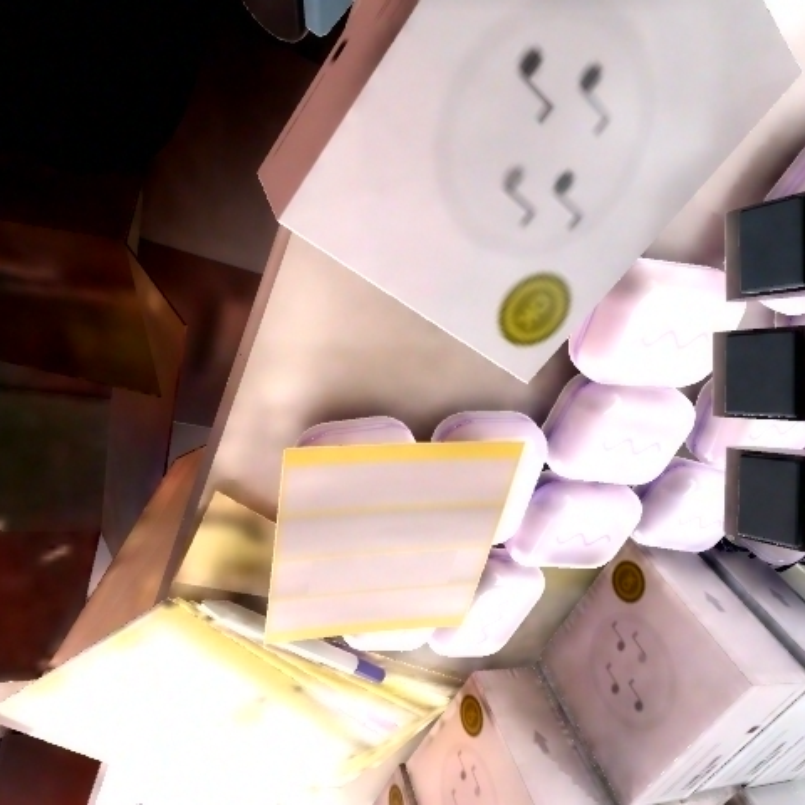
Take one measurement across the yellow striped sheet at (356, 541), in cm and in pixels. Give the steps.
Actual size ≈ 8.9 cm
Edge pixels: (275, 544), (492, 538)
Size in pixels = √((492 - 275)² + (544 - 538)²) = 217 px
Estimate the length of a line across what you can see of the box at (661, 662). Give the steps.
Actual size ≈ 11.1 cm
Edge pixels: (583, 734), (736, 596)
Size in pixels = √((736 - 583)² + (734 - 596)²) = 206 px
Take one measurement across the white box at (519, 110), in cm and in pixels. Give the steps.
Actual size ≈ 9.5 cm
Edge pixels: (359, 5), (677, 213)
Size in pixels = √((677 - 359)² + (213 - 5)²) = 380 px
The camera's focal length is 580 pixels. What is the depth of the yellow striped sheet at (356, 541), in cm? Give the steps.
Depth = focal length · actual size / size in pixels = 580 · 8.9 / 217 = 23.8 cm
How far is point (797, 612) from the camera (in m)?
0.30
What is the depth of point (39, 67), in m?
0.41
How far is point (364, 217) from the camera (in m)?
0.13
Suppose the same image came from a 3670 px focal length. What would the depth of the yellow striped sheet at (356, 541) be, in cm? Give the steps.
Depth = focal length · actual size / size in pixels = 3670 · 8.9 / 217 = 150.5 cm
